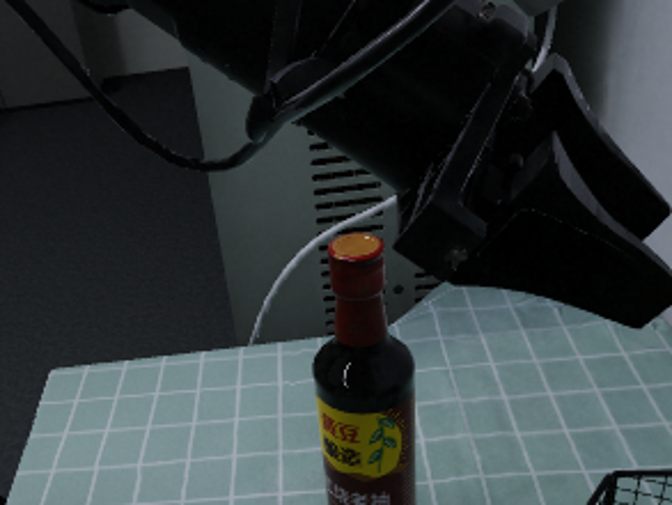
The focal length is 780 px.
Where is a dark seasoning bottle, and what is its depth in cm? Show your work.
Position in the image: (356, 485)
Opposite edges: (317, 402), (415, 400)
Size in pixels = √((415 - 317)² + (402 - 400)²) = 98 px
Actual size ≈ 5.9 cm
Distance = focal length · actual size / size in pixels = 780 · 5.9 / 98 = 47.0 cm
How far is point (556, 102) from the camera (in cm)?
28.4
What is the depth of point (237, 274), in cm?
88.1
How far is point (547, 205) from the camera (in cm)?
23.3
